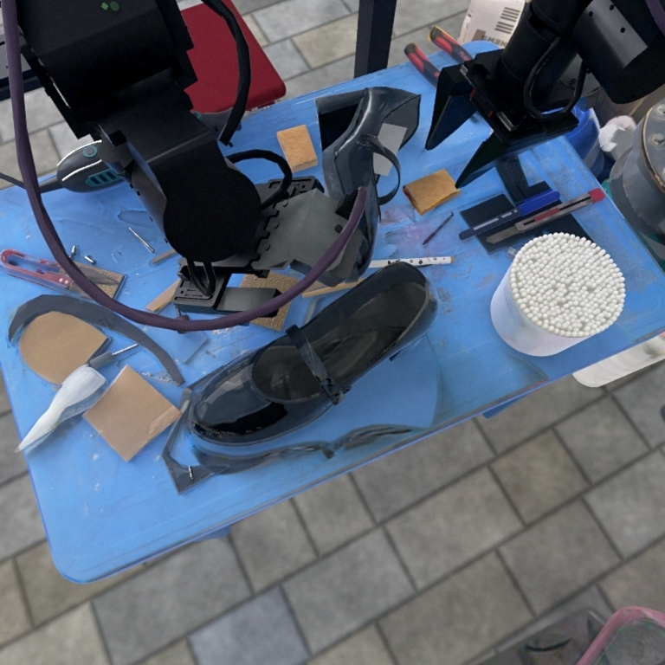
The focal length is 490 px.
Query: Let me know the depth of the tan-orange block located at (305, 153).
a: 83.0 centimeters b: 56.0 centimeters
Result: b
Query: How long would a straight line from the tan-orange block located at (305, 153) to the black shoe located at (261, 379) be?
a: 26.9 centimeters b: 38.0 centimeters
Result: a
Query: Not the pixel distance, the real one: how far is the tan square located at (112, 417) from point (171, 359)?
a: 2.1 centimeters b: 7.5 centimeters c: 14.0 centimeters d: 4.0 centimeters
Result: b
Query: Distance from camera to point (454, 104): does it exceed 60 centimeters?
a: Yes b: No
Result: b
